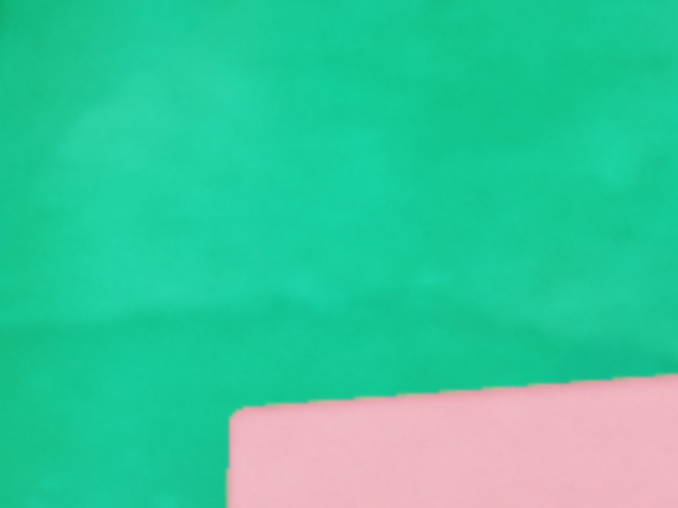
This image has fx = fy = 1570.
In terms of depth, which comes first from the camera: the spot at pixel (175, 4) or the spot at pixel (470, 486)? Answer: spot at pixel (470, 486)
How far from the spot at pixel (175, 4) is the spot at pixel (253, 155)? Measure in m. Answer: 0.03
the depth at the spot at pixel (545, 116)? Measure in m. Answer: 0.22
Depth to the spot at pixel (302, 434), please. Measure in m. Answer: 0.16
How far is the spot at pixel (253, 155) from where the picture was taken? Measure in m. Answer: 0.24
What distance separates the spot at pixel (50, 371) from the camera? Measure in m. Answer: 0.24
